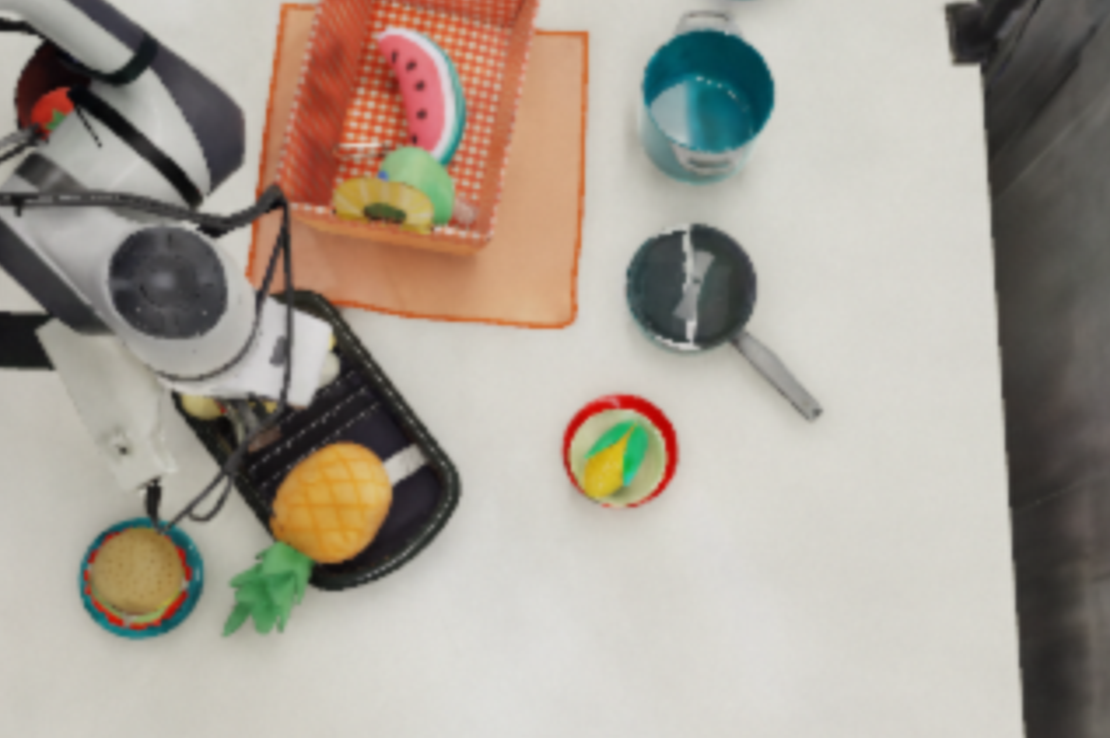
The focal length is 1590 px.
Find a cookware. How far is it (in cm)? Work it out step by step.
Position in the image: (698, 267)
Endpoints: (626, 286), (756, 286)
Span in pixels = 756 - 626 = 130 px
True span ≈ 11.1 cm
Depth = focal length × true span / span in pixels = 1590 × 11.1 / 130 = 135.8 cm
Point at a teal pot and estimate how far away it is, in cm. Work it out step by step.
Position in the image: (716, 82)
Endpoints: (640, 97), (772, 97)
Span in pixels = 772 - 640 = 132 px
True span ≈ 12.3 cm
Depth = focal length × true span / span in pixels = 1590 × 12.3 / 132 = 148.2 cm
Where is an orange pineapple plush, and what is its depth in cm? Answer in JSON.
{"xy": [306, 505], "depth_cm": 124.1}
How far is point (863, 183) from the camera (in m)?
1.430
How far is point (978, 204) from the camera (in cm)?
143.7
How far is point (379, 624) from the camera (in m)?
1.312
